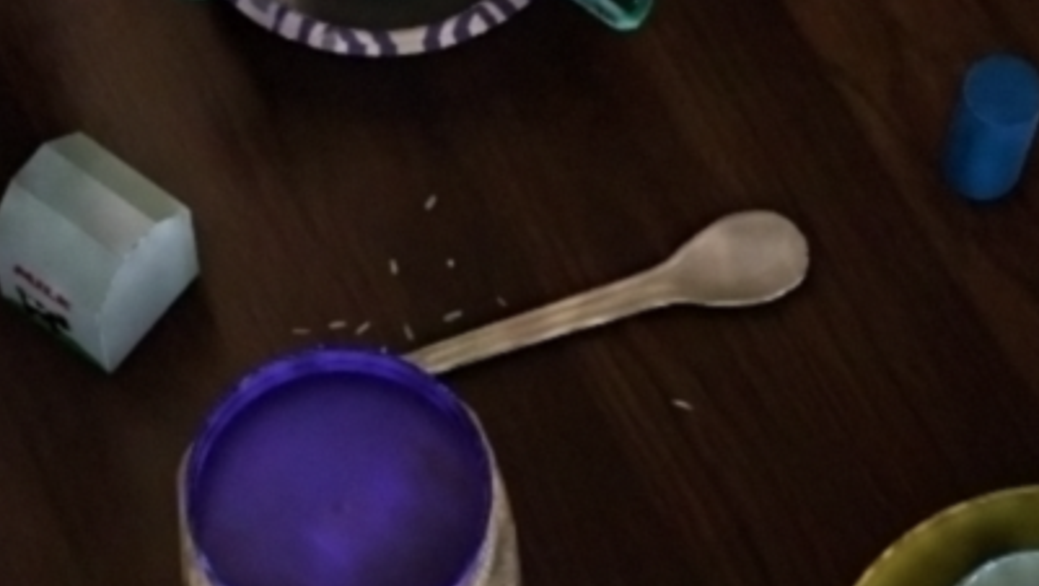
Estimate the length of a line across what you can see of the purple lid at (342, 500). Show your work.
Real span: about 9.3 cm
Opposite edges: (184, 500), (491, 500)
Span in pixels = 491 - 184 = 307 px
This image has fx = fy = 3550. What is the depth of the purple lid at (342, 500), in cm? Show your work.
Depth = focal length * real span / span in pixels = 3550 * 9.3 / 307 = 107.5 cm
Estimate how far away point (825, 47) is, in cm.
133.1
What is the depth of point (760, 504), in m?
1.249
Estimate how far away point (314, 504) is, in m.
1.080
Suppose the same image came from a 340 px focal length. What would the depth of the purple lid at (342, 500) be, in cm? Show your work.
Depth = focal length * real span / span in pixels = 340 * 9.3 / 307 = 10.3 cm
